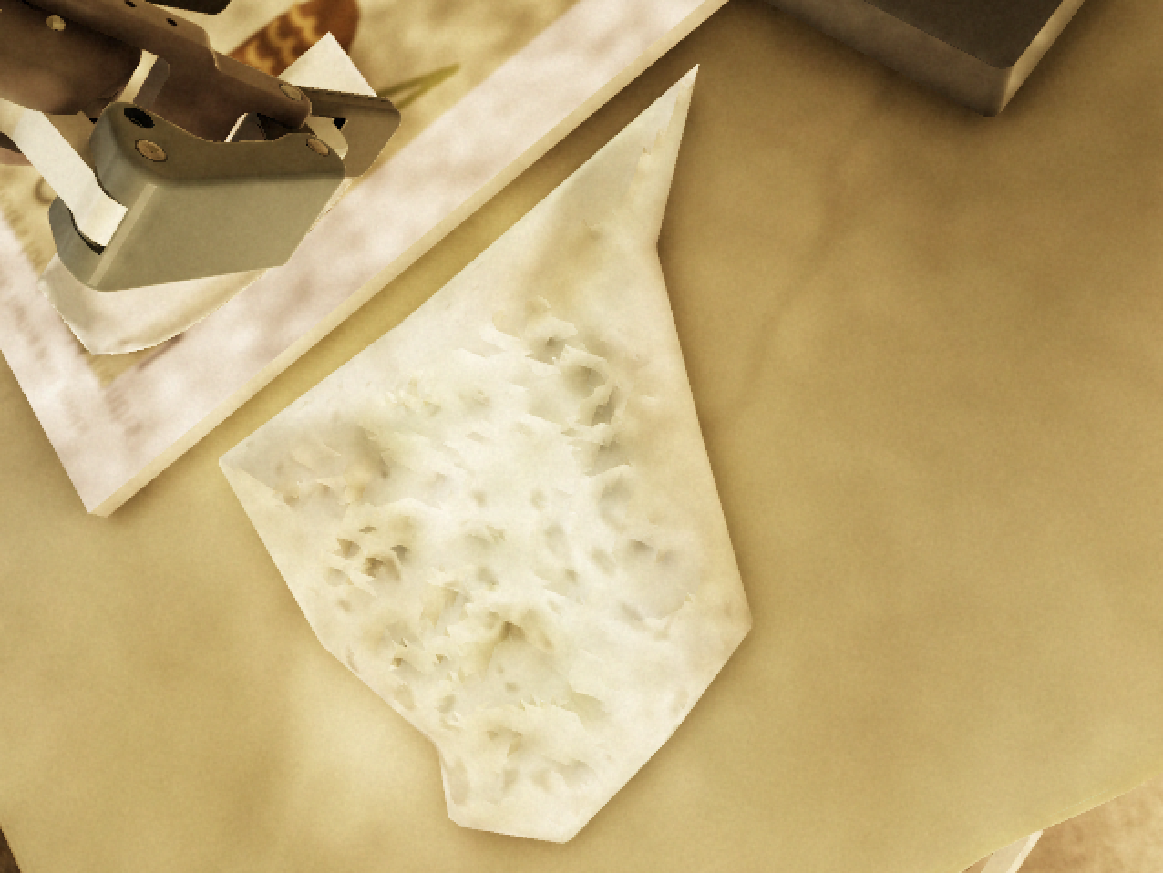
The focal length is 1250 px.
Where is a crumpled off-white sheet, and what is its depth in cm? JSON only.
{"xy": [538, 401], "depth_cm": 29.7}
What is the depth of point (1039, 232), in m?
0.309
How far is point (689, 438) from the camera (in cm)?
31.0
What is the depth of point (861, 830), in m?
0.280
